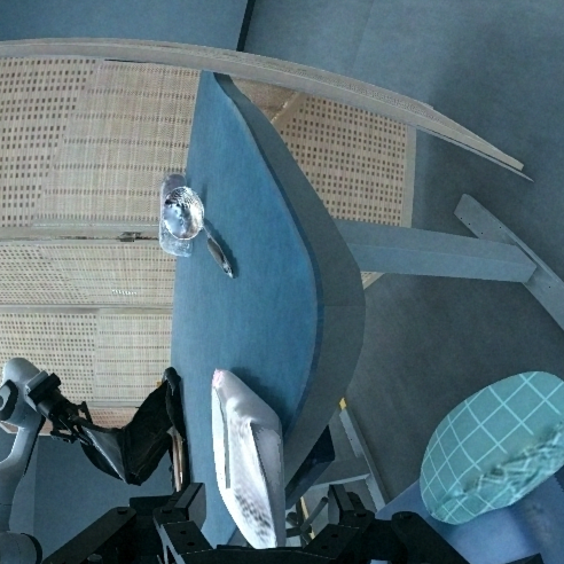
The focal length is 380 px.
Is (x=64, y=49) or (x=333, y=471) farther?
(x=333, y=471)

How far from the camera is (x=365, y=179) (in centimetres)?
107.7

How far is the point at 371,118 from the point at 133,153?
684 mm

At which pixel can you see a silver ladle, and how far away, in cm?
[190, 222], 52.4 cm

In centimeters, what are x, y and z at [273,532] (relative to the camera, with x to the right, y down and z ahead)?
(-0.4, 11.8, 15.3)

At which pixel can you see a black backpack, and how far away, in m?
(153, 422), 0.810 m

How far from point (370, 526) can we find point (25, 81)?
1.10m

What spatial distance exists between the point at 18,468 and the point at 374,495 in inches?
48.29

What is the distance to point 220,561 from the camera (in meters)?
0.09

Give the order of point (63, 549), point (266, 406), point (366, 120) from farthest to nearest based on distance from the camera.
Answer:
1. point (366, 120)
2. point (266, 406)
3. point (63, 549)

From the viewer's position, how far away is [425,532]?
11.2cm

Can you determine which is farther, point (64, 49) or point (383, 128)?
point (383, 128)

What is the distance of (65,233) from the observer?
0.84 m

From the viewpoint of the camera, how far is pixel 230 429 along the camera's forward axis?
0.19 m

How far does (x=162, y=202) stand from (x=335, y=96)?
35.7cm

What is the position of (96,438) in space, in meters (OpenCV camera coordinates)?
(-0.406, 0.336, 0.715)

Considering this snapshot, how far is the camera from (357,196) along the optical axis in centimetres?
107.6

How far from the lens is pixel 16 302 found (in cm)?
113.3

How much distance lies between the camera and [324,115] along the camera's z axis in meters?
1.00
